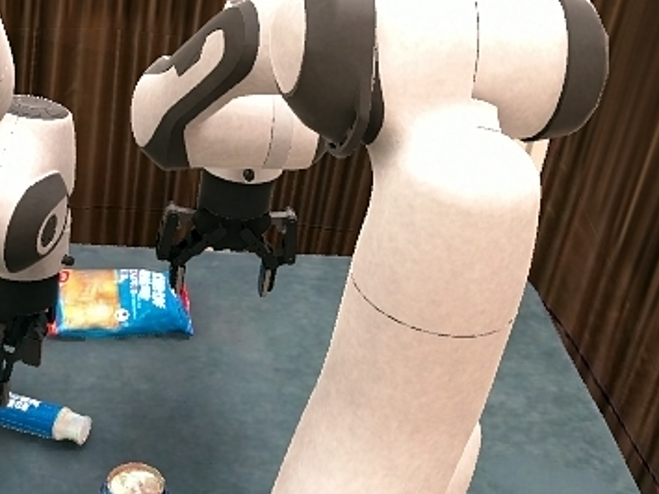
* **depth gap pixel (591, 166) vs pixel (155, 82):** 80 cm
* **3D distance between pixel (103, 208) and pixel (155, 82):** 111 cm
* **measured depth of pixel (281, 10):** 75 cm
